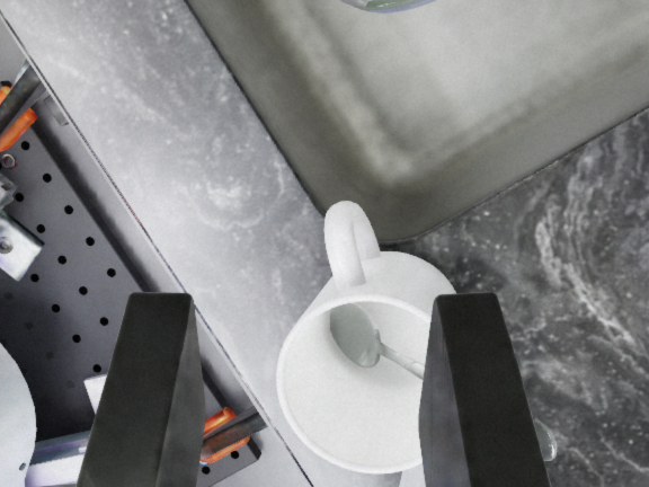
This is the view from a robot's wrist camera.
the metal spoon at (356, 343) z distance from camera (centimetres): 42.8
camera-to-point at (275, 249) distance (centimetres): 44.8
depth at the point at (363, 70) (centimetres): 55.8
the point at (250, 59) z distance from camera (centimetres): 47.1
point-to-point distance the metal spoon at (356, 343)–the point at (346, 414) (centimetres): 3.8
